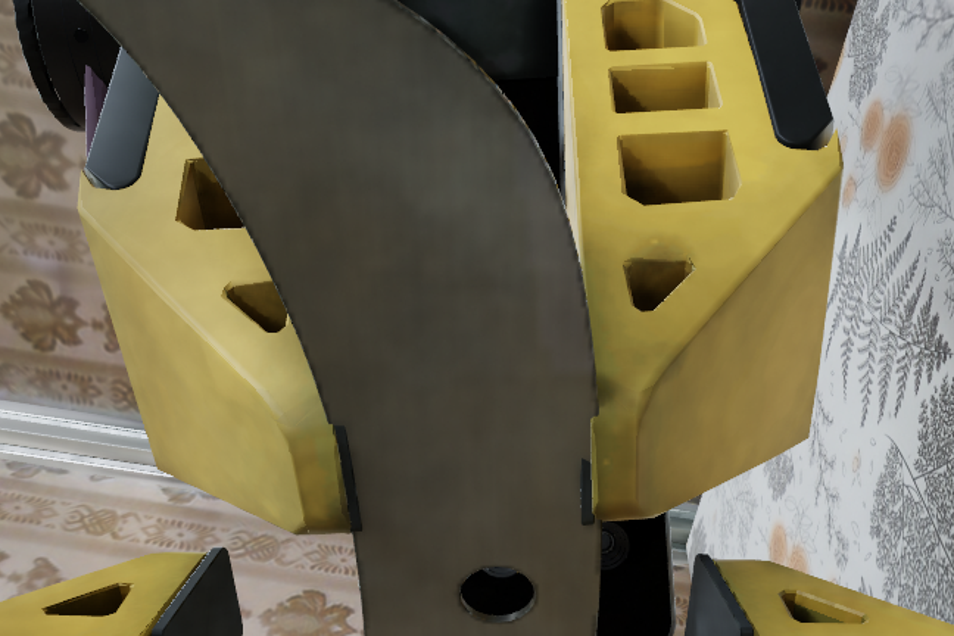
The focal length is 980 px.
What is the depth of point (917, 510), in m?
0.411
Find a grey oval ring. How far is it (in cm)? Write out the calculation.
Pixel: (423, 243)
Edges: (297, 335), (567, 213)
Span in pixels = sqrt((567 - 297)^2 + (335 - 213)^2) = 296 px
Real span: about 2.2 cm
Depth = focal length * real span / span in pixels = 980 * 2.2 / 296 = 7.3 cm
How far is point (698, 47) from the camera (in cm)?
10.3
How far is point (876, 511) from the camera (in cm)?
45.2
